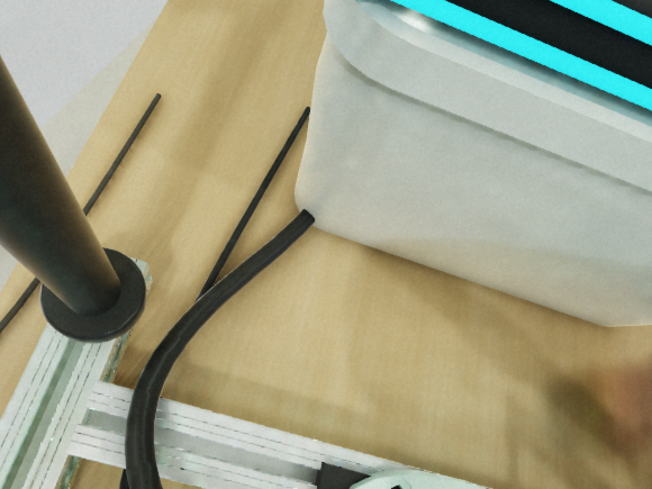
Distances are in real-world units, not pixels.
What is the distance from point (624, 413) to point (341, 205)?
296mm

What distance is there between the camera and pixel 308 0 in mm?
431

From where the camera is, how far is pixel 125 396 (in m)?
0.20

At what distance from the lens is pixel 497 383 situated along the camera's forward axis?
0.32 meters

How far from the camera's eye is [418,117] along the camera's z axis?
0.17 metres

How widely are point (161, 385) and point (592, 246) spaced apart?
24.7 cm

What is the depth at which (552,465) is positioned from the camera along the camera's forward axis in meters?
0.31

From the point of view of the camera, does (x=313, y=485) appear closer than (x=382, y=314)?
Yes

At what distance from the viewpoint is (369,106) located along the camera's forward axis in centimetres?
17.2

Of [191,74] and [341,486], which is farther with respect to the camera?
[191,74]

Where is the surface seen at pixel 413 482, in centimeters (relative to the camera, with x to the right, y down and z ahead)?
(4.9, 13.5, 22.3)

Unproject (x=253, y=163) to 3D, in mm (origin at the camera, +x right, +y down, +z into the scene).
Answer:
(-61, -66, 332)

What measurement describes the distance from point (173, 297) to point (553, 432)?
1.003ft

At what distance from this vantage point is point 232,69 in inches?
14.36

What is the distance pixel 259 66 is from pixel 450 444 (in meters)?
0.35

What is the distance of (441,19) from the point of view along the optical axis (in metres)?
0.13

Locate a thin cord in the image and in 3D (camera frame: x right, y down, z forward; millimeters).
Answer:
[275,165], at (-42, -63, 330)
